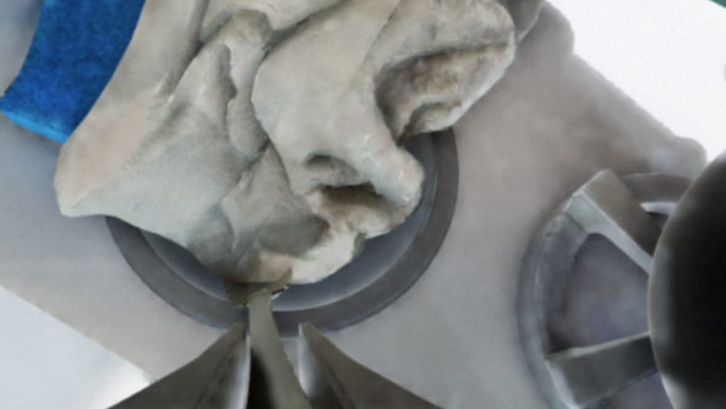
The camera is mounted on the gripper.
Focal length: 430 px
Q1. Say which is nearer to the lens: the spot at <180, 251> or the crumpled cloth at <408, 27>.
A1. crumpled cloth at <408, 27>

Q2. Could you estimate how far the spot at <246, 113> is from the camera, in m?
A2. 0.171

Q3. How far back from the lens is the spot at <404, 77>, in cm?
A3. 18.4

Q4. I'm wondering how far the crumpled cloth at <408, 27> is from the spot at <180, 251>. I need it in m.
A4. 0.140

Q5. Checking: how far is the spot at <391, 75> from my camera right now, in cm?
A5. 17.8

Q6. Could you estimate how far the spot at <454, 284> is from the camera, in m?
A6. 0.196

